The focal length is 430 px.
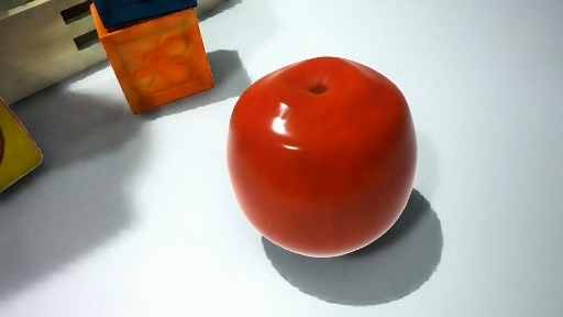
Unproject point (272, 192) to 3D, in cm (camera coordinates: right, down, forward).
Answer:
(-0.3, 1.1, 14.1)

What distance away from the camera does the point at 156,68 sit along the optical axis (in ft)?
0.852

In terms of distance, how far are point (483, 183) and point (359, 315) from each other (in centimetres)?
9.0

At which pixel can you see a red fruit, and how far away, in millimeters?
(302, 193), 137 millimeters

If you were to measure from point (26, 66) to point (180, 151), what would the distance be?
138mm

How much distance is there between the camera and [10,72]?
0.937 feet

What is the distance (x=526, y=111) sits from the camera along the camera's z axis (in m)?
0.235

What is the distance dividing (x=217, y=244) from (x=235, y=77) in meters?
0.134

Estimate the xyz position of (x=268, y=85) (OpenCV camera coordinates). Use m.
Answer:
(-0.004, -0.026, 0.151)

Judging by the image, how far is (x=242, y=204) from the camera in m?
0.159

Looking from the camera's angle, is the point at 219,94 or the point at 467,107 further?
the point at 219,94

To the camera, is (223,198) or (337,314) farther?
(223,198)

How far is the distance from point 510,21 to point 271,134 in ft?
0.824

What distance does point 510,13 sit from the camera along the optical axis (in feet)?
1.020

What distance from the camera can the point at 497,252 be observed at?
0.579 feet

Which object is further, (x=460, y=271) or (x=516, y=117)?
(x=516, y=117)

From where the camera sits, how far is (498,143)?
0.722ft

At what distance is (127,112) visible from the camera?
275 millimetres
